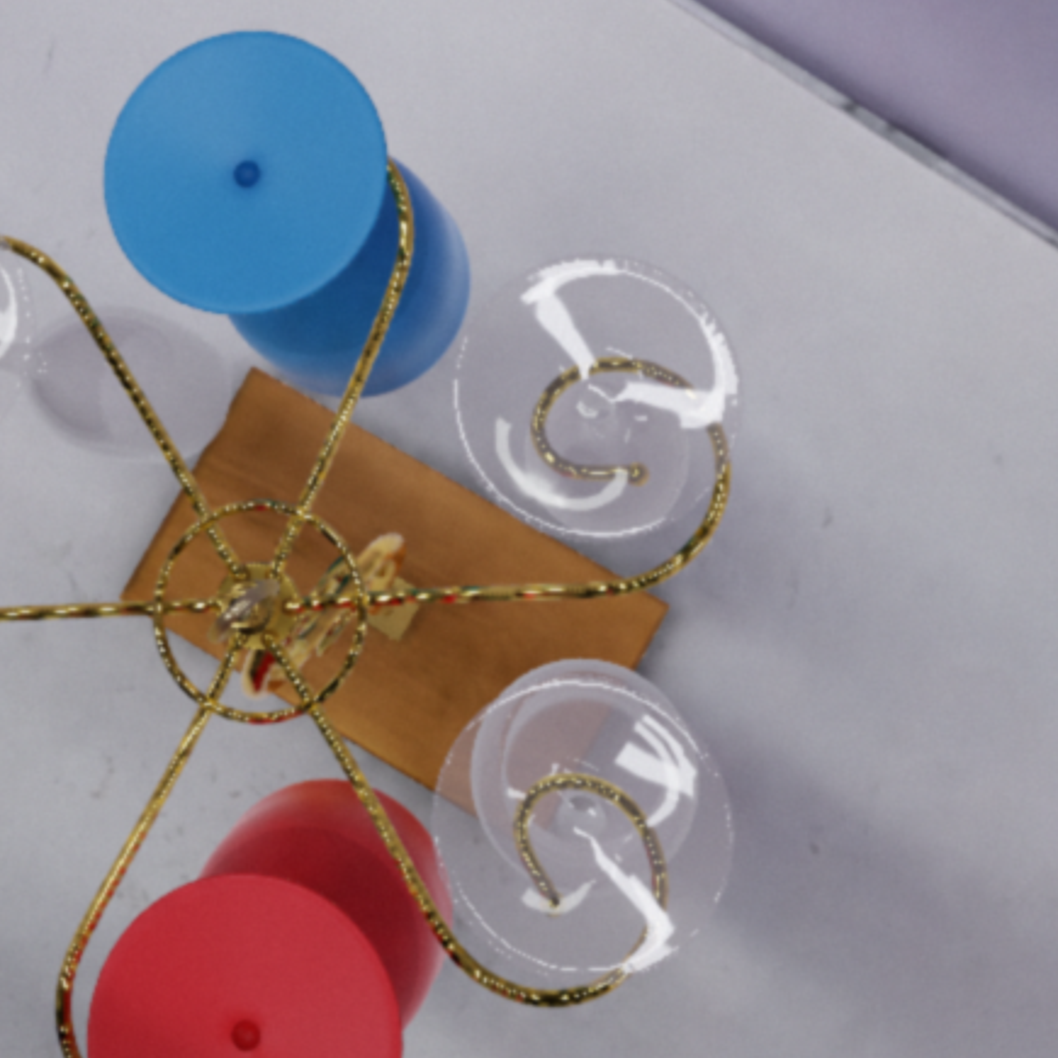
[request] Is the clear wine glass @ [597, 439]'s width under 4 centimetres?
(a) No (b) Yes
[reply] (a) No
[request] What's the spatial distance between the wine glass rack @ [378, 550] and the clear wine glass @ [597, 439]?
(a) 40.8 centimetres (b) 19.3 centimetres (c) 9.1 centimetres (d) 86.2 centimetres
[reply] (b) 19.3 centimetres
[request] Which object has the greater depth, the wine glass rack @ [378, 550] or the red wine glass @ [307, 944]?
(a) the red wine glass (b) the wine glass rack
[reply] (b) the wine glass rack
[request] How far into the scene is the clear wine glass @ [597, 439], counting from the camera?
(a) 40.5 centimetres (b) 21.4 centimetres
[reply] (a) 40.5 centimetres
